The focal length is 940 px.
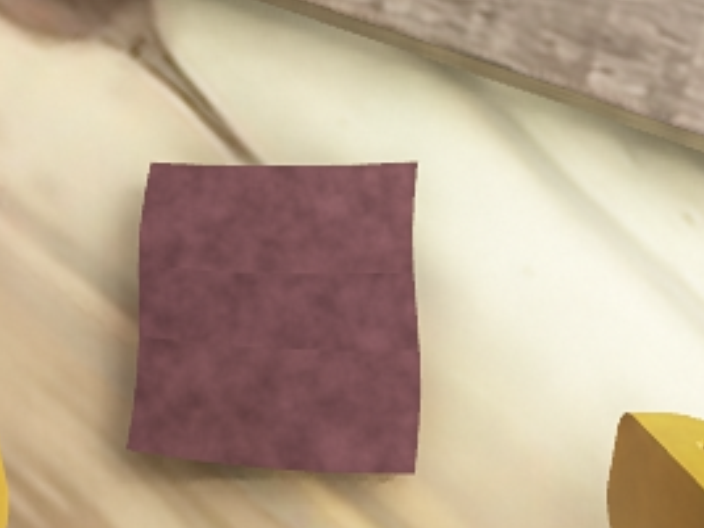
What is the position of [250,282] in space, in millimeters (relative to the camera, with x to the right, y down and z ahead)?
(-14, 2, 129)

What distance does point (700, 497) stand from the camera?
0.08 m

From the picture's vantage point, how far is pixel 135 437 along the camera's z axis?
0.413 feet

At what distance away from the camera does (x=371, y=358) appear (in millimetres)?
129

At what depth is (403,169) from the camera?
0.439 ft

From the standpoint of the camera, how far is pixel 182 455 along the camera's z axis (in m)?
0.13

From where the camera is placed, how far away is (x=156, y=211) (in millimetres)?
130

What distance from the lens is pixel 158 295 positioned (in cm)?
12.8

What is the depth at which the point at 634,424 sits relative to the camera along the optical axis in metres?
0.09

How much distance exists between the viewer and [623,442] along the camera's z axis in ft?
0.31
